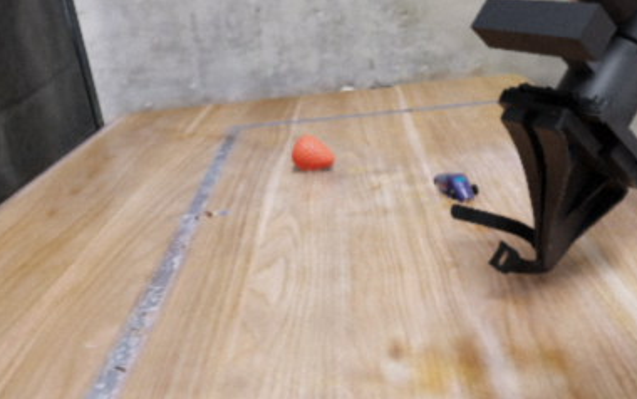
Input: How far away does the spot at pixel [592, 243] sit from the point where this was shot in m? No need to be exact. Leave out the unit.
Output: 0.65
Input: How far away does the purple toy car located at [460, 180] sit from the point where this was shot in m? No need to be exact. Leave out the unit.
Output: 0.79
Input: How far away does the spot at pixel [550, 59] sit from the point where this was shot in m? No need to be exact. Leave out the unit.
Output: 1.40
Input: How far away does the red strawberry located at [319, 155] sit from the point where this was shot in m? No need to be exact. Leave out the unit.
Output: 0.92
Input: How far away does the spot at pixel [193, 17] sit from the point where this was shot in m? No need to be exact. Leave out the unit.
Output: 1.40
